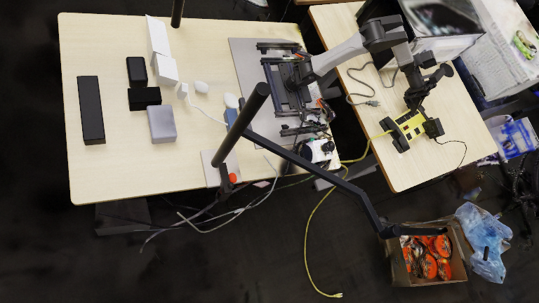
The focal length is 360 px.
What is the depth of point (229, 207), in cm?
193.8
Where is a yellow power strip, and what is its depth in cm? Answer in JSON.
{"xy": [406, 117], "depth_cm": 151.4}
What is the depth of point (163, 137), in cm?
112.8
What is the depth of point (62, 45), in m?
1.180
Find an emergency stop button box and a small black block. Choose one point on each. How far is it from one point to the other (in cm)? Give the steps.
Emergency stop button box: pixel (321, 153), depth ≈ 125.8 cm
Small black block: pixel (138, 63), depth ≈ 118.9 cm
Difference across the image ≈ 68.3 cm
Depth difference = 125.8 - 118.9 = 6.9 cm
Straight-line distance = sqrt(difference across the image^2 + depth difference^2) = sqrt(68.3^2 + 6.9^2) = 68.6 cm
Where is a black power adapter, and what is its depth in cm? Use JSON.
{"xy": [429, 128], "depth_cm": 150.0}
